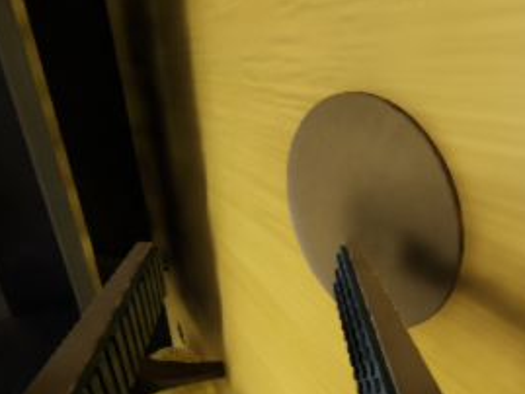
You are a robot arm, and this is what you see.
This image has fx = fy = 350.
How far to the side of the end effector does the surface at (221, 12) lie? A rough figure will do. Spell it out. Left: two centimetres
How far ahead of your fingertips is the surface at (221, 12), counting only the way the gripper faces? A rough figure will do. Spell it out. Fifteen centimetres
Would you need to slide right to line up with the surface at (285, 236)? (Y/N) Y
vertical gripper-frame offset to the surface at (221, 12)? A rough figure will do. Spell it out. Up: eight centimetres
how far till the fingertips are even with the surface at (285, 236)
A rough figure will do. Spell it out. Eight centimetres
